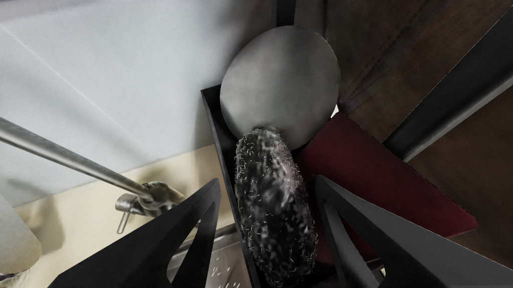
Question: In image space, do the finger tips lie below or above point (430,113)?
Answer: below

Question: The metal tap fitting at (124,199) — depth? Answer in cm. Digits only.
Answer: 18.0

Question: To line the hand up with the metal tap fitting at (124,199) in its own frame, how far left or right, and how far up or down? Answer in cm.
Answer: left 14.6, down 6.0

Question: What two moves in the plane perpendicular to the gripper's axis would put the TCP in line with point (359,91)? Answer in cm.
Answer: right 10.5, up 3.8

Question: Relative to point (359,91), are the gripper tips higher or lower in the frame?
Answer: lower

